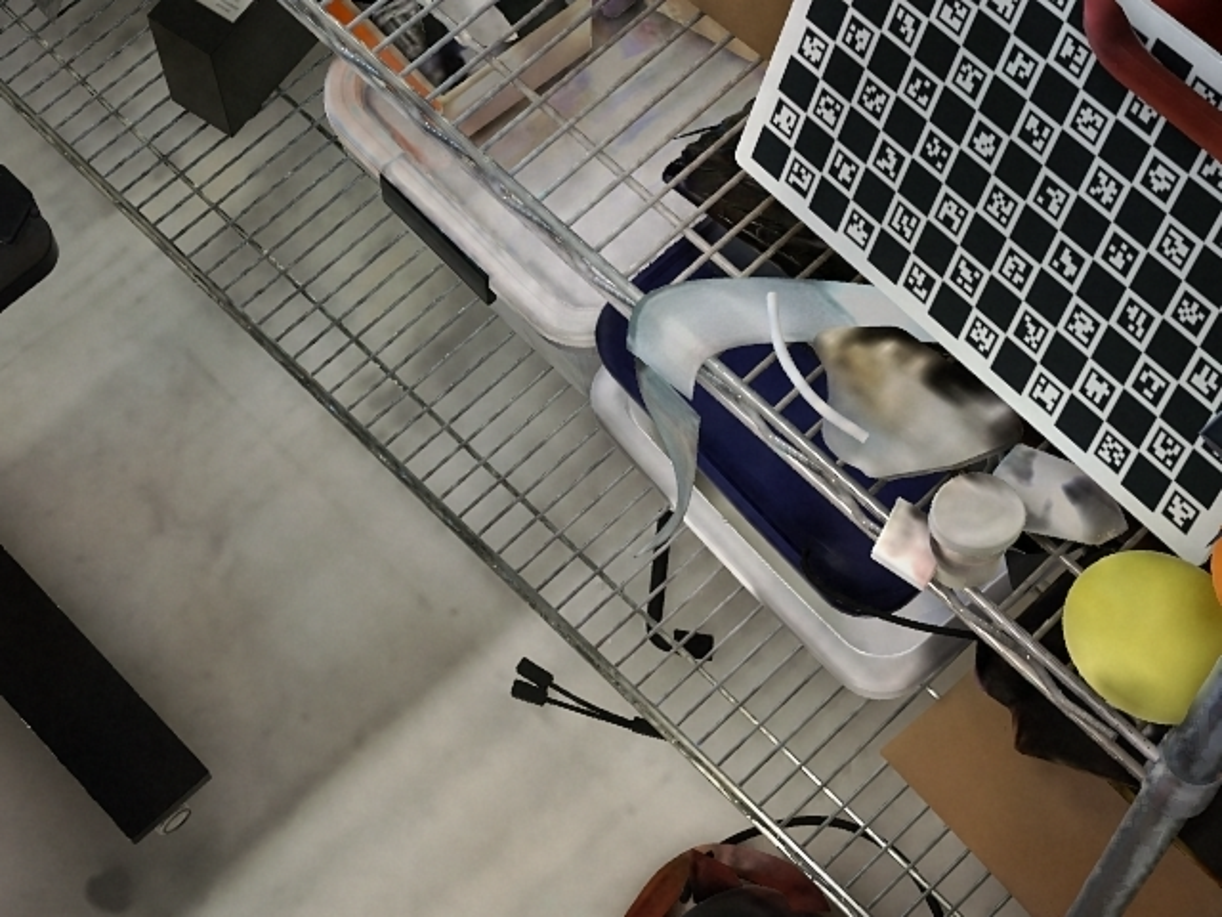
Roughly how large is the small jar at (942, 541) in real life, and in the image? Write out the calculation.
Actual size: about 6.1 cm
Opposite edges: (915, 586), (985, 473)
Size in pixels = sqrt((985 - 915)^2 + (586 - 473)^2) = 133 px
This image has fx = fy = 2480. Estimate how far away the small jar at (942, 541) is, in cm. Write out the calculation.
Distance = focal length * actual size / size in pixels = 2480 * 6.1 / 133 = 113.7 cm
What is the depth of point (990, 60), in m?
1.049
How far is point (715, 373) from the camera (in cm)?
116.5
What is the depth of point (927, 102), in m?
1.081
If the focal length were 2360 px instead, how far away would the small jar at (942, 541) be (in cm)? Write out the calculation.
Distance = focal length * actual size / size in pixels = 2360 * 6.1 / 133 = 108.2 cm
